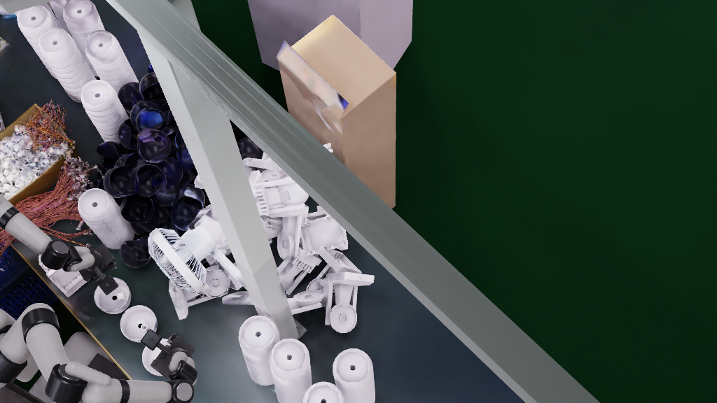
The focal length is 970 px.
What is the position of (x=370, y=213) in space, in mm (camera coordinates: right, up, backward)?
(15, -14, -1185)

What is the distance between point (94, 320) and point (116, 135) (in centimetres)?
60.4

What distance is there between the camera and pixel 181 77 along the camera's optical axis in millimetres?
1505

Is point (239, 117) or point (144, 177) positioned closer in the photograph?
point (239, 117)

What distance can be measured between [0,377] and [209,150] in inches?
42.50

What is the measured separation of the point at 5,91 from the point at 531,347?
2.699m

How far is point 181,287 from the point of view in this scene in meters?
2.645

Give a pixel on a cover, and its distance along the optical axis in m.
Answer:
(120, 183), 2.971 m

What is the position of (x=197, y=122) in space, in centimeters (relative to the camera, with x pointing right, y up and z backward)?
(-27.3, 13.3, -163.5)

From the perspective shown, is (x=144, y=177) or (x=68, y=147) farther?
(x=68, y=147)

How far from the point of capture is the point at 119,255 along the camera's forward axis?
3091 mm

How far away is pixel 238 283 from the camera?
2939mm

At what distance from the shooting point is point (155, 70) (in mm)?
1546

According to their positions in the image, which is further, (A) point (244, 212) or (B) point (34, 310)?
(B) point (34, 310)

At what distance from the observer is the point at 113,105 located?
3.007 meters

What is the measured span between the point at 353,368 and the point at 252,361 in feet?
0.947

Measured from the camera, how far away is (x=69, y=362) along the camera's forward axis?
88.68 inches

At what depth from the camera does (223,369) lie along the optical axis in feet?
9.630
